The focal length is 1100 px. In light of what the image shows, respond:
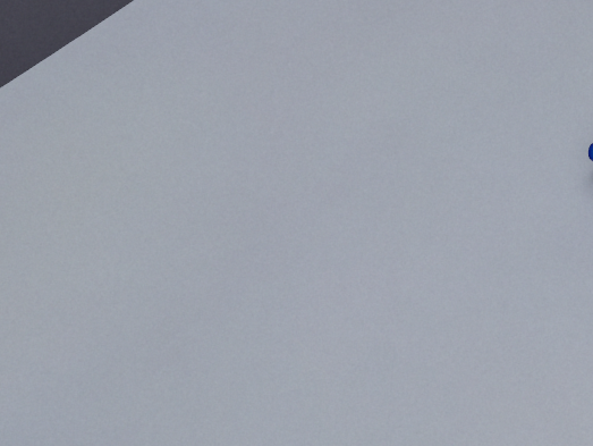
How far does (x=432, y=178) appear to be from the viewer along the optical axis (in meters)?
0.253

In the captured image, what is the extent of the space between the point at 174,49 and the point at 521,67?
10.0 centimetres

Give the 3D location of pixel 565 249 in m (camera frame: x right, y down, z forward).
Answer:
(0.057, 0.006, 0.230)

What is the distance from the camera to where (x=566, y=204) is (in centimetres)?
23.7

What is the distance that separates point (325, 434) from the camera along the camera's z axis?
22.2 cm

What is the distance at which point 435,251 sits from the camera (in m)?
0.240

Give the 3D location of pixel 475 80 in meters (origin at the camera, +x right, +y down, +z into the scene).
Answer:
(0.044, -0.035, 0.268)

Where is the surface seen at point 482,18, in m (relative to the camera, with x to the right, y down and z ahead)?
(0.048, -0.053, 0.281)

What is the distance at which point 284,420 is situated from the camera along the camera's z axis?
22.7cm

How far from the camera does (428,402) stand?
21.9 centimetres

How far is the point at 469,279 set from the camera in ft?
0.765

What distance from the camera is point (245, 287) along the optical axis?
0.822 feet

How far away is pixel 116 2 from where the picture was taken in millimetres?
728
